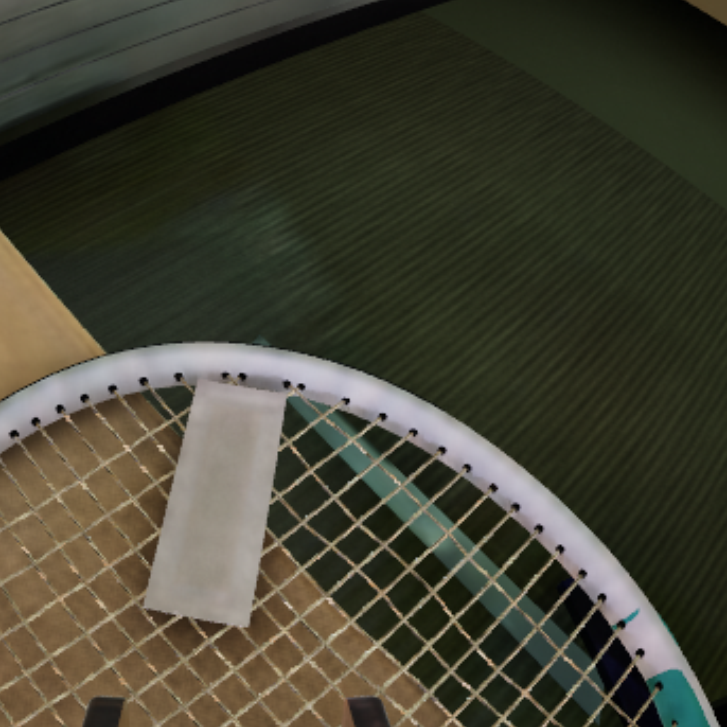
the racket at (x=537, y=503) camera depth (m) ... 0.27
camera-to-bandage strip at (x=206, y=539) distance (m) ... 0.25
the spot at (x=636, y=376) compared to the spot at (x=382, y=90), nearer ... spot at (x=636, y=376)
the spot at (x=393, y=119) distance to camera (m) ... 1.75
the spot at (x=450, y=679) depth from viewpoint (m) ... 1.00
